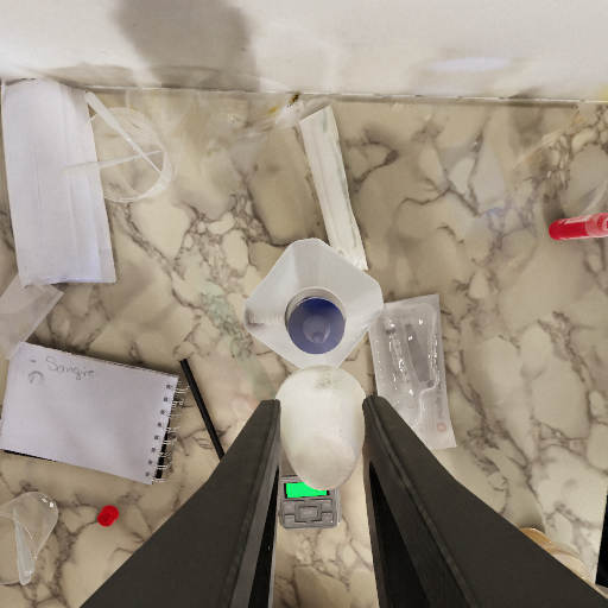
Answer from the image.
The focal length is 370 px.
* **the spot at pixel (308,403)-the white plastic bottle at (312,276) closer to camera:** The spot at pixel (308,403).
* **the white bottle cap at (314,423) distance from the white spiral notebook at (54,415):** 36.6 cm.
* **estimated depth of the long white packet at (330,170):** 32.7 cm.
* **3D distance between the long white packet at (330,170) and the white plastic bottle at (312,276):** 18.9 cm.
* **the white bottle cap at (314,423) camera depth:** 8.0 cm.
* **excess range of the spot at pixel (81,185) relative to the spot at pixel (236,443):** 26.1 cm.
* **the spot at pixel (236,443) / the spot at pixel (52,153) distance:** 36.2 cm.
